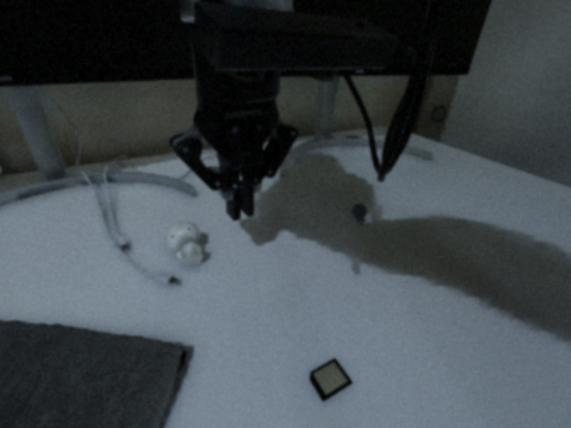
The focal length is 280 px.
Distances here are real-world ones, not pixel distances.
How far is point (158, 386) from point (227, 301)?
0.345 ft

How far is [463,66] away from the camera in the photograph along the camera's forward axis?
0.674m

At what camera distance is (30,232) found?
384mm

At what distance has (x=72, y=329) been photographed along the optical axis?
254mm

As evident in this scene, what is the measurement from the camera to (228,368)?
0.836 feet

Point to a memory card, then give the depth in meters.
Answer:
(326, 385), 0.248 meters

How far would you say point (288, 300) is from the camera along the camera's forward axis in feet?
1.062

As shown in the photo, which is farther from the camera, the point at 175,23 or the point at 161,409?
the point at 175,23

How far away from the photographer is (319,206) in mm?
500

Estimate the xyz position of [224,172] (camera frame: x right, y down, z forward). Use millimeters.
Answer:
(-63, -42, 271)

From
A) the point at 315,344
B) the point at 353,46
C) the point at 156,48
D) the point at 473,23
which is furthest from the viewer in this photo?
the point at 473,23

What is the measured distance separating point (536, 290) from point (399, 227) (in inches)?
6.86

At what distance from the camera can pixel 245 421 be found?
0.732 feet

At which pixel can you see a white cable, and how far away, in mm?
[160, 277], 320 mm

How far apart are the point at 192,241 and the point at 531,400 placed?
1.208 ft

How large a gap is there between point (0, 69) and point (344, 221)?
52.0cm

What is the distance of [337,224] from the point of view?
1.498ft

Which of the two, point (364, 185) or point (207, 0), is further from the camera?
point (364, 185)

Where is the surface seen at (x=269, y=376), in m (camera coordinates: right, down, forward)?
(-0.016, 0.144, 0.252)
